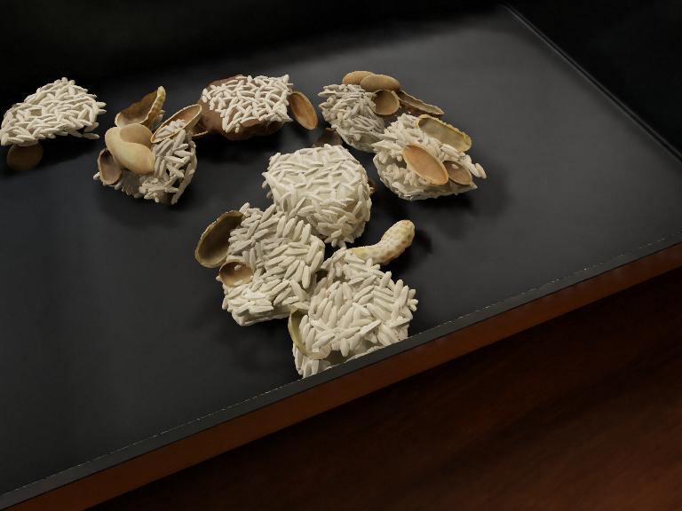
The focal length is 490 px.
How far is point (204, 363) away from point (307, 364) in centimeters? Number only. 3.2
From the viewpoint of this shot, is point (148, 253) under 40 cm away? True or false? True
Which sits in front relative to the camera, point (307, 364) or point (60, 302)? point (307, 364)
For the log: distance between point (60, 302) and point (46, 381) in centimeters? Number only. 2.5
